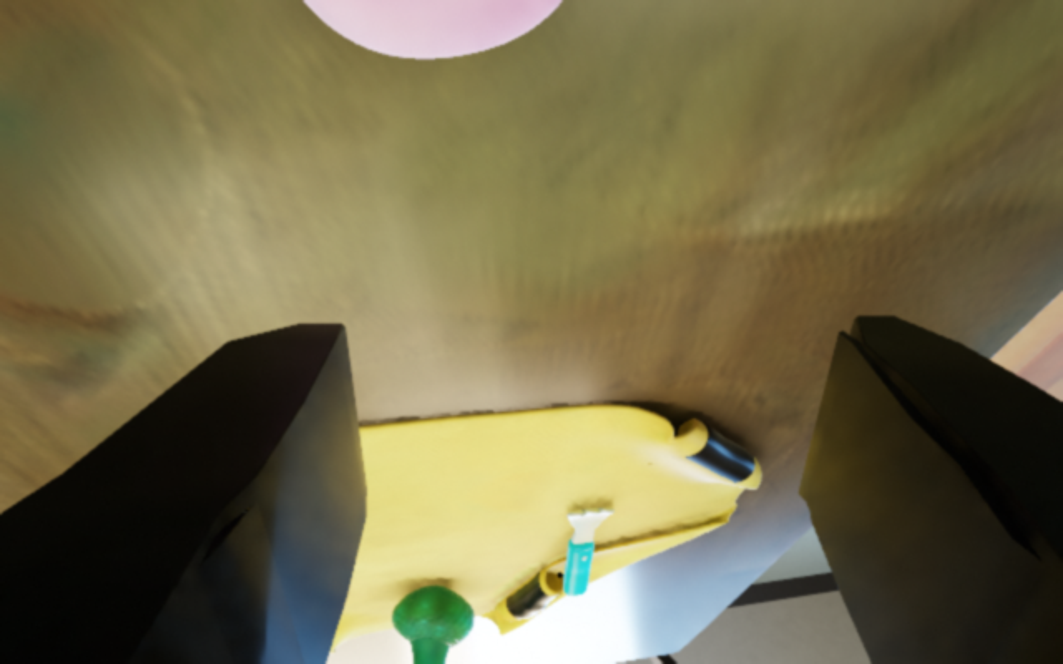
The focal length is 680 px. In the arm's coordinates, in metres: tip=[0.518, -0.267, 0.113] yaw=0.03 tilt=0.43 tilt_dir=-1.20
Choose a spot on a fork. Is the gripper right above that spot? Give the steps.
Fork: pixel (580, 551)
Spot straight below the gripper: (496, 11)
Error right in the image ≈ 0.030 m
Error up in the image ≈ -0.291 m
Image right, in the arm's axes = (cos(yaw), sin(yaw)) = (cos(0.03), sin(0.03)) = (1.000, 0.030)
Image up, in the arm's axes = (-sin(yaw), cos(yaw)) = (-0.030, 1.000)
Move = error right × image right + error up × image up = 0.030 × (1.000, 0.030) + (-0.291) × (-0.030, 1.000) = (0.039, -0.290) m
New position = tip + move = (0.518, -0.267) + (0.039, -0.290) = (0.557, -0.557) m
Distance to move = √(0.039² + (-0.290)²) = 0.293 m
Lined up (within 0.02 m)? 0.293 ≥ 0.02, so no
